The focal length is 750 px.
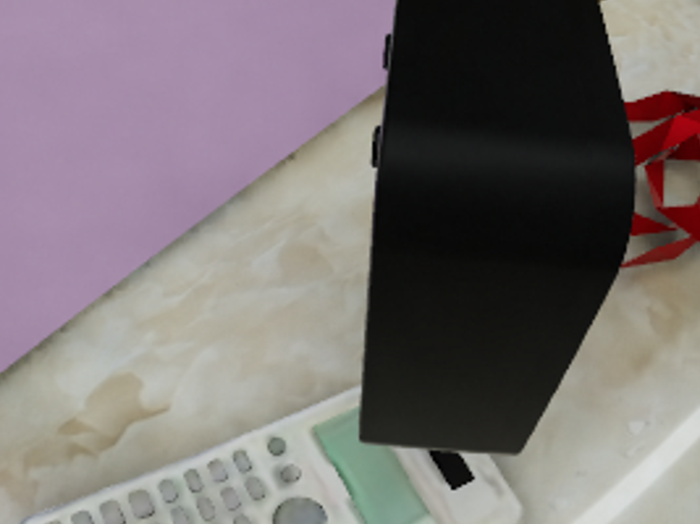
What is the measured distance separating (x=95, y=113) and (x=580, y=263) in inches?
12.72

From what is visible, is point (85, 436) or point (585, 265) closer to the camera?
point (585, 265)

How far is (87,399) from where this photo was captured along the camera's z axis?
11.42 inches

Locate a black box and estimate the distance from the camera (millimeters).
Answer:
(546, 145), 113 millimeters

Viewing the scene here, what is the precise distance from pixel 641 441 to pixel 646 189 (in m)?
0.140

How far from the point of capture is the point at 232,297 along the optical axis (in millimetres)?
322

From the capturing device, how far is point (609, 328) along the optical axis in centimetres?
31.5

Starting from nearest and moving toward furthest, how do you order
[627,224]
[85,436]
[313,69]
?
[627,224] < [85,436] < [313,69]

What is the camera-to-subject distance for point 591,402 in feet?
0.967

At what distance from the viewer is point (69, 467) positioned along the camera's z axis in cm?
27.2

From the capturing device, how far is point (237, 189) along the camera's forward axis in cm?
35.3

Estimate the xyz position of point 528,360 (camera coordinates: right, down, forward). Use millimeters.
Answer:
(34, 19, 142)

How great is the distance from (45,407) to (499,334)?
8.62 inches

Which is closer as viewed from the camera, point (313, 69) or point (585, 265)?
point (585, 265)

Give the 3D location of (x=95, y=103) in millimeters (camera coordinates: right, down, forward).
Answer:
(-138, -84, 382)

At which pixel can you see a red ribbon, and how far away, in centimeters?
(690, 124), 37.3 centimeters

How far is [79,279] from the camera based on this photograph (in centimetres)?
32.0

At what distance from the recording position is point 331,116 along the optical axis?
0.384m

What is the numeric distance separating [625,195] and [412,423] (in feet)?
0.266
